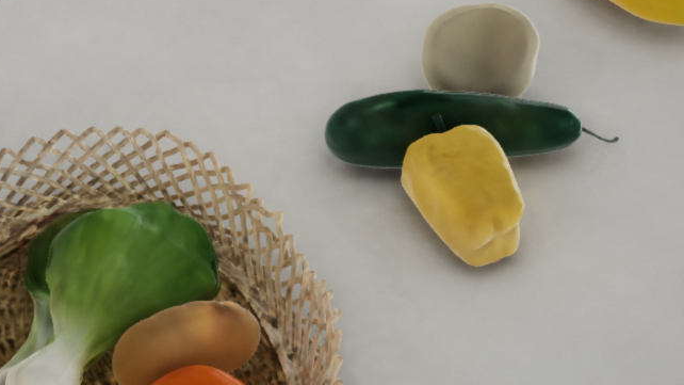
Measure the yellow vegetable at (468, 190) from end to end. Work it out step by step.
True span: about 9.3 cm
Endpoints: (429, 134), (512, 253)
Apparent span = sqrt((512 - 429)^2 + (253 - 134)^2) = 145 px
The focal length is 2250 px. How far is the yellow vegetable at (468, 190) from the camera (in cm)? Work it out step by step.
Distance = focal length * true span / apparent span = 2250 * 9.3 / 145 = 144.3 cm
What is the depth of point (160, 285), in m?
1.350
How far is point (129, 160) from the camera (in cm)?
149.9
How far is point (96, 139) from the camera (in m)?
1.515
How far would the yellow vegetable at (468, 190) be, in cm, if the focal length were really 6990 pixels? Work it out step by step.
Distance = focal length * true span / apparent span = 6990 * 9.3 / 145 = 448.3 cm
